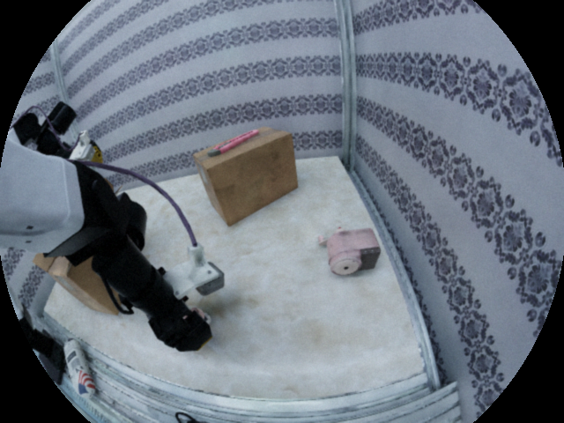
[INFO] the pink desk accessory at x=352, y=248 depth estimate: 310mm
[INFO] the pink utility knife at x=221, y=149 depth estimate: 411mm
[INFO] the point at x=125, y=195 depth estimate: 207mm
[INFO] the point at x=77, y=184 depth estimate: 87mm
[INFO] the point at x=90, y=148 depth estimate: 270mm
